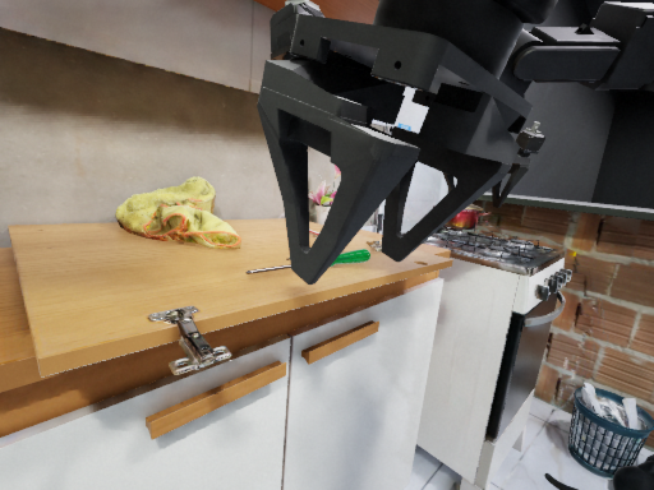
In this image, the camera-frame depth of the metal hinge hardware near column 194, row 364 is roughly 28 centimetres.
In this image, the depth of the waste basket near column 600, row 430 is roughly 129 centimetres.
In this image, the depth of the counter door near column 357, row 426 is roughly 71 centimetres.
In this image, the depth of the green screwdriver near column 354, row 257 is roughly 56 centimetres.
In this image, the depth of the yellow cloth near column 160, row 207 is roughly 69 centimetres.
